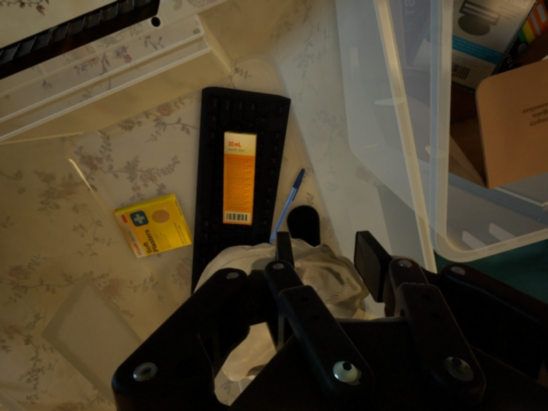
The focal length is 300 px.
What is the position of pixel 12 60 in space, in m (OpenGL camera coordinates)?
(-0.134, 0.075, -0.155)

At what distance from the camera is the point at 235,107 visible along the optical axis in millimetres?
428

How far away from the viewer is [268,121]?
44.1 centimetres

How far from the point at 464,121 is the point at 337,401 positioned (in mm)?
503

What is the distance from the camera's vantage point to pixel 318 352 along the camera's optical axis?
2.91 inches

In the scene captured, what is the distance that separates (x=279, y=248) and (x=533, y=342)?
0.10 meters

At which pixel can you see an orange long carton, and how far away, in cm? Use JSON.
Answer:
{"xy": [238, 142], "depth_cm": 40.8}

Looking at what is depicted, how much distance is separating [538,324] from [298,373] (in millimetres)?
75

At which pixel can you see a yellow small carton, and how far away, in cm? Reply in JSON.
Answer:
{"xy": [161, 228], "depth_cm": 46.5}

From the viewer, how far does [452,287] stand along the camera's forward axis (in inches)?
4.58

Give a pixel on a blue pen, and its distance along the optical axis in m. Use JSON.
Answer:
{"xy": [279, 223], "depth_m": 0.525}

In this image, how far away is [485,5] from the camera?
13.44 inches

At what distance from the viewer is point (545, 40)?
1.308ft

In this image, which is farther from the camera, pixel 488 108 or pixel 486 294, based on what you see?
pixel 488 108

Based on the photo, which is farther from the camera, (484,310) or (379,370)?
(484,310)

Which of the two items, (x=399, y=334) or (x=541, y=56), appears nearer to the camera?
(x=399, y=334)

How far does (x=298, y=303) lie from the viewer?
0.09m

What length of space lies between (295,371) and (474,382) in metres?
0.04

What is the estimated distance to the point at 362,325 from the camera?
0.299 ft

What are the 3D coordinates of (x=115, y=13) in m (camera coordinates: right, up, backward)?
(-0.084, 0.102, -0.160)
